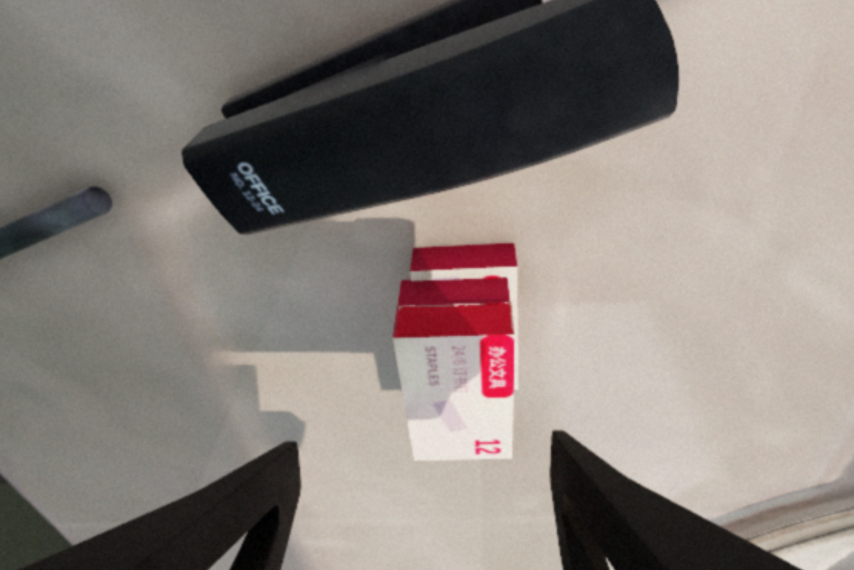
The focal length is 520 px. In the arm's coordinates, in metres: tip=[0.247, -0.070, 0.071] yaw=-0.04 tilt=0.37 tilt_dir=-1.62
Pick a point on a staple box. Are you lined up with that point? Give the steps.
Staple box: pixel (471, 375)
Going straight down, the gripper lands at: (437, 275)
Gap right in the picture: about 0.013 m
Gap up in the picture: about -0.019 m
Picture right, in the arm's axes = (cos(yaw), sin(yaw)) = (cos(-0.04), sin(-0.04)) = (0.999, -0.040)
Picture up, in the arm's axes = (-sin(yaw), cos(yaw)) = (0.040, 0.999)
Move = gap right * picture right + gap up * picture up = 0.013 * (0.999, -0.040) + (-0.019) * (0.040, 0.999) = (0.012, -0.020) m
Target = tip + move = (0.247, -0.070) + (0.012, -0.020) = (0.259, -0.090) m
Distance to move = sqrt(0.012^2 + (-0.020)^2) = 0.023 m
Lined up (within 0.02 m)? 0.023 >= 0.02, so no
